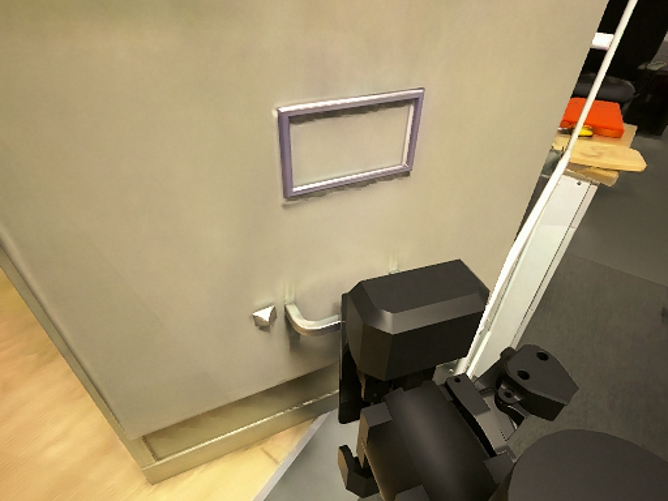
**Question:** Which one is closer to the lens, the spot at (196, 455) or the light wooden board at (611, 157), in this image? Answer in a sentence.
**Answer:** The spot at (196, 455) is closest.

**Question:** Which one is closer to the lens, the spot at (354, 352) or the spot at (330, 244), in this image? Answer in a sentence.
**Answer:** The spot at (354, 352) is closest.

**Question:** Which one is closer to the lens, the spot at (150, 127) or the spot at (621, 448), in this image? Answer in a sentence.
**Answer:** The spot at (621, 448) is closest.

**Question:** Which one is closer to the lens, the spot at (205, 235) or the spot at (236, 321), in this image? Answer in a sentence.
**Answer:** The spot at (205, 235) is closest.

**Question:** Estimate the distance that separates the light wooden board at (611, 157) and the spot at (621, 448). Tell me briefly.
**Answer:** Just about 1061 millimetres.

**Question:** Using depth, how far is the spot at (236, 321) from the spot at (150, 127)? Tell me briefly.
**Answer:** Close to 142 millimetres.

